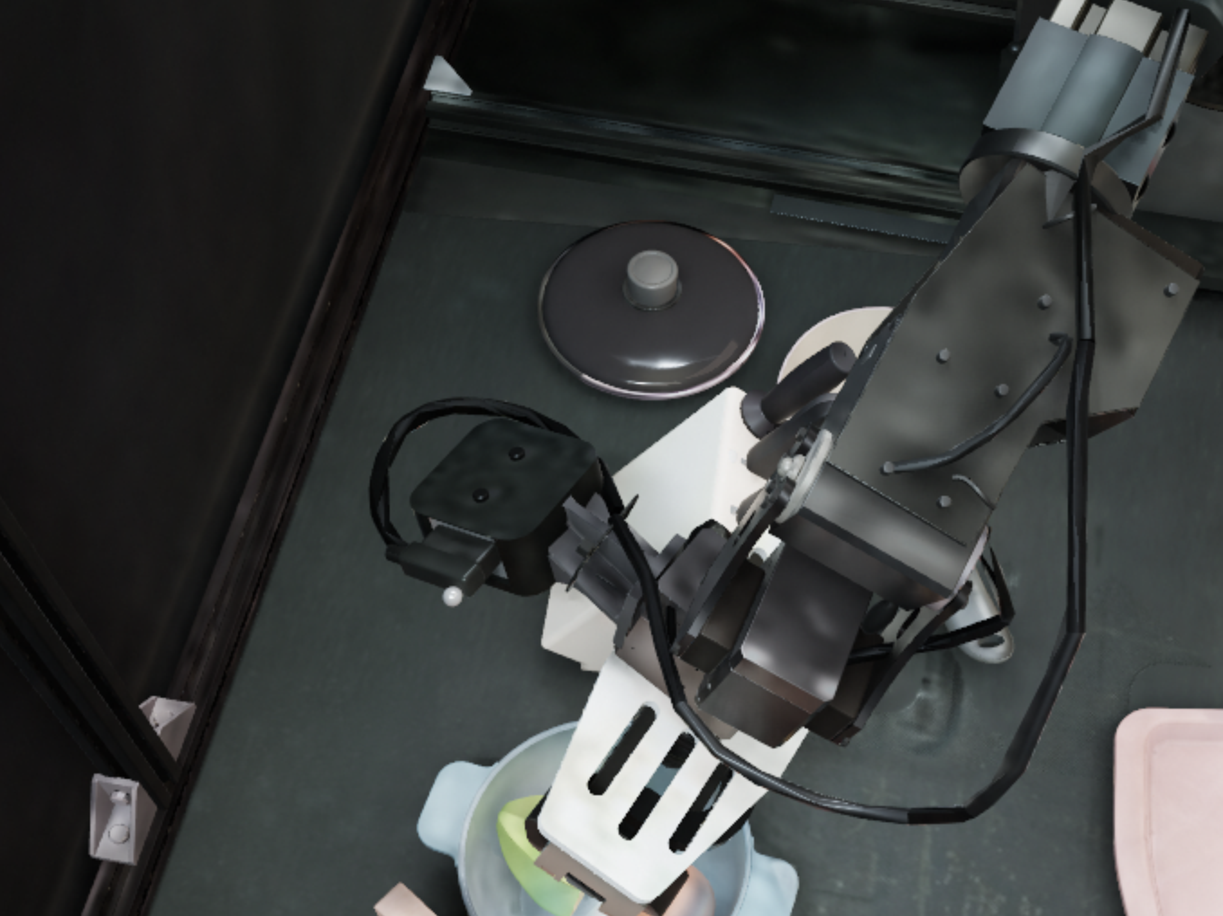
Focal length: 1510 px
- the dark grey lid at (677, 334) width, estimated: 12 centimeters
